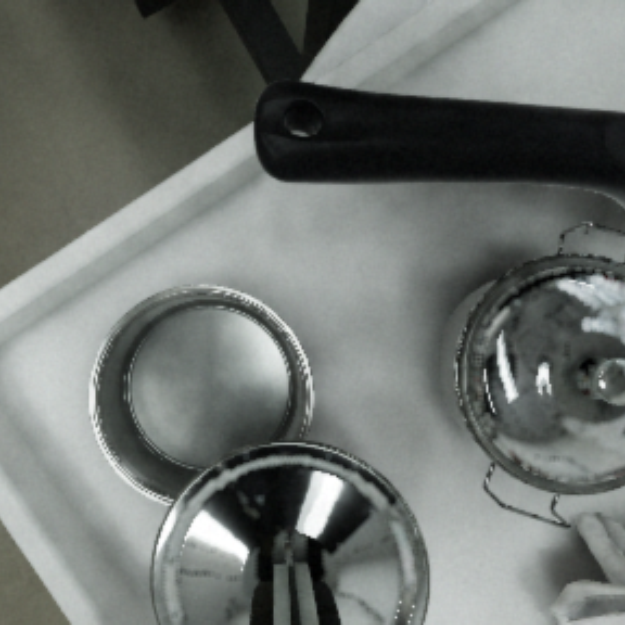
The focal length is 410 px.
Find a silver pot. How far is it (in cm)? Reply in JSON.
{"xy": [450, 346], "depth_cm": 18.8}
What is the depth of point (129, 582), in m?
0.201
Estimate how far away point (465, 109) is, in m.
0.125
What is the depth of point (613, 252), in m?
0.206
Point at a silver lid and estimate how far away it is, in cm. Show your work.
Position in the image: (576, 350)
Endpoints: (576, 258), (576, 492)
Size in pixels = 492 - 258 = 234 px
Real size ≈ 9.5 cm
Depth = focal length · real size / size in pixels = 410 · 9.5 / 234 = 16.6 cm
